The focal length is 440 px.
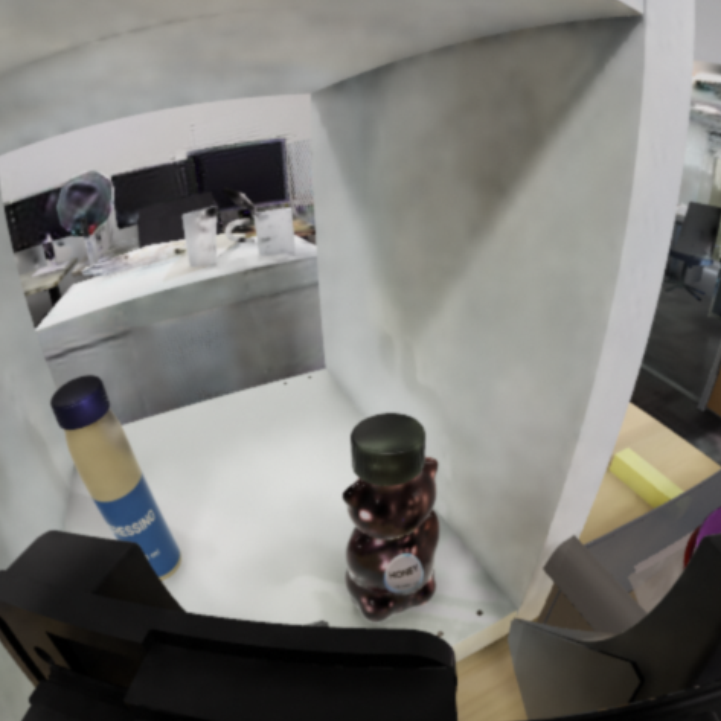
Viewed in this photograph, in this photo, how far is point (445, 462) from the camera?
1.046 feet

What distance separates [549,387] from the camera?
199mm

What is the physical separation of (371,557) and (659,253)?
0.21 metres

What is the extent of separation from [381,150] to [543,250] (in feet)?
0.57

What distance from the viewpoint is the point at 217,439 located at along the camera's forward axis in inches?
17.90

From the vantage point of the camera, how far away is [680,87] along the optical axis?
11.9 cm

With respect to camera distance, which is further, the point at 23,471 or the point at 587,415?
the point at 23,471

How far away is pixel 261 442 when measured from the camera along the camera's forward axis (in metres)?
0.45

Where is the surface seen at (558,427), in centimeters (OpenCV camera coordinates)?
(9.6, 3.1, 19.8)

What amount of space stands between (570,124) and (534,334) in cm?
10.1

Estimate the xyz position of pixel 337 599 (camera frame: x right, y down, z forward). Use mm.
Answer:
(-19, 166, 280)

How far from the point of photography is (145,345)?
656mm

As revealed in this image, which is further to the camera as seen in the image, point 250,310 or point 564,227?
point 250,310

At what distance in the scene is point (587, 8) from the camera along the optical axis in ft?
0.36

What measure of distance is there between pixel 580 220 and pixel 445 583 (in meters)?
0.25

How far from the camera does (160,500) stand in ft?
1.23

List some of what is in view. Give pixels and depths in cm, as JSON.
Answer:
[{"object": "yellow block", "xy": [628, 474], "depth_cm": 39.9}]

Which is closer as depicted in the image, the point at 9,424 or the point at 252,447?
the point at 9,424
